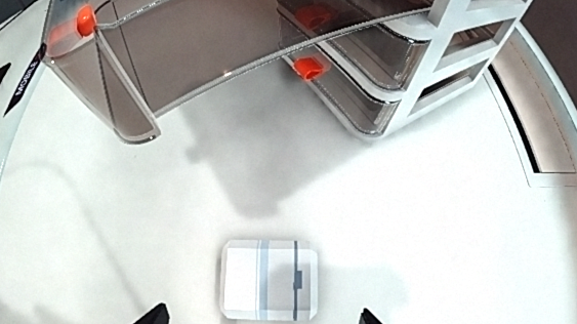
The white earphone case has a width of 2.1 inches.
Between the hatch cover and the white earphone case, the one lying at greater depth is the hatch cover.
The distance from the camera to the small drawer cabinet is 2.0 inches.
